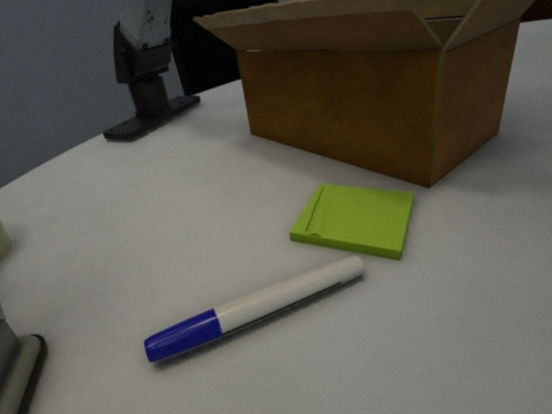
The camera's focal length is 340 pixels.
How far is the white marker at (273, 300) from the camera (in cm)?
20.6
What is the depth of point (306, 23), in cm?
28.1
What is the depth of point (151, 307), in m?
0.23
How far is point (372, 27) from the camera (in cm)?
24.4
